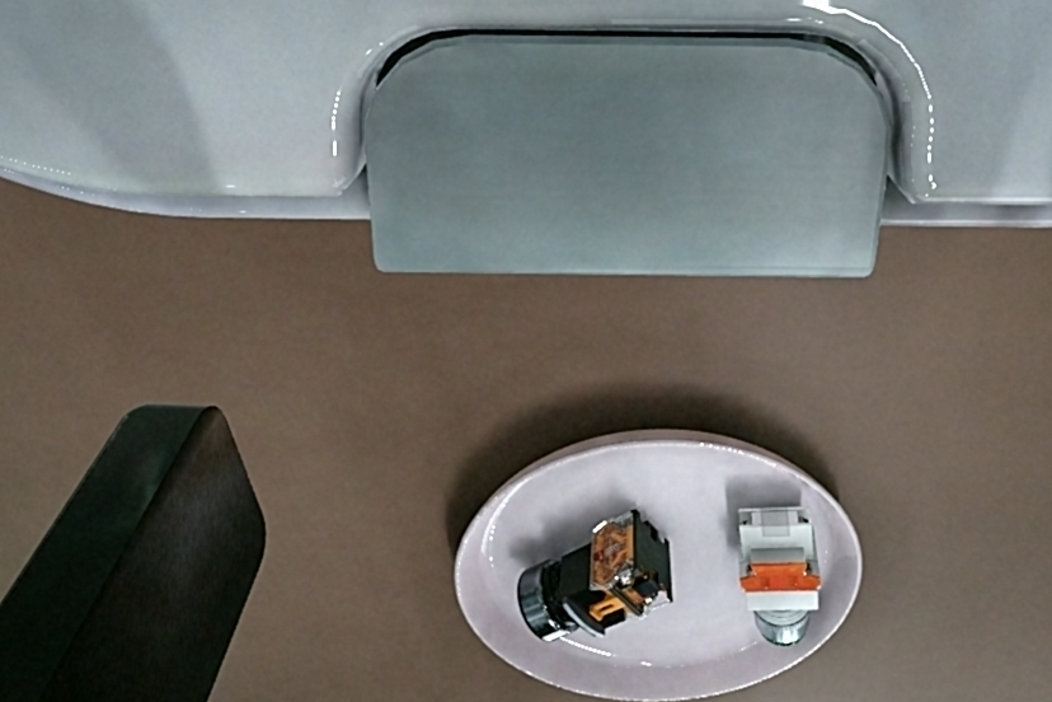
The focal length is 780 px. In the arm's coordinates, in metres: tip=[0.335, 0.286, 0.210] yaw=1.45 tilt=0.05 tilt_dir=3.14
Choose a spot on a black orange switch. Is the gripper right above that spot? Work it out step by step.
Black orange switch: pixel (628, 581)
Spot straight below the gripper: (632, 14)
Offset right in the image ≈ 0.002 m
Offset up in the image ≈ -0.222 m
Image right, in the arm's axes = (cos(yaw), sin(yaw)) = (cos(1.45), sin(1.45)) = (0.121, 0.993)
Image up, in the arm's axes = (-sin(yaw), cos(yaw)) = (-0.993, 0.121)
Move = offset right × image right + offset up × image up = 0.002 × (0.121, 0.993) + (-0.222) × (-0.993, 0.121) = (0.221, -0.025) m
Goal = tip + move = (0.335, 0.286) + (0.221, -0.025) = (0.556, 0.261) m
Length of the move = √(0.221² + (-0.025)²) = 0.222 m
Lined up (within 0.02 m)? 0.222 ≥ 0.02, so no
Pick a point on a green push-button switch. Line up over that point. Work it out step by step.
Green push-button switch: pixel (776, 542)
Spot straight below the gripper: (632, 14)
Offset right in the image ≈ 0.067 m
Offset up in the image ≈ -0.210 m
Image right, in the arm's axes = (cos(yaw), sin(yaw)) = (cos(1.45), sin(1.45)) = (0.121, 0.993)
Image up, in the arm's axes = (-sin(yaw), cos(yaw)) = (-0.993, 0.121)
Move = offset right × image right + offset up × image up = 0.067 × (0.121, 0.993) + (-0.210) × (-0.993, 0.121) = (0.217, 0.041) m
Goal = tip + move = (0.335, 0.286) + (0.217, 0.041) = (0.552, 0.327) m
Length of the move = √(0.217² + 0.041²) = 0.221 m
Lined up before moving (within 0.02 m)? 0.221 ≥ 0.02, so no
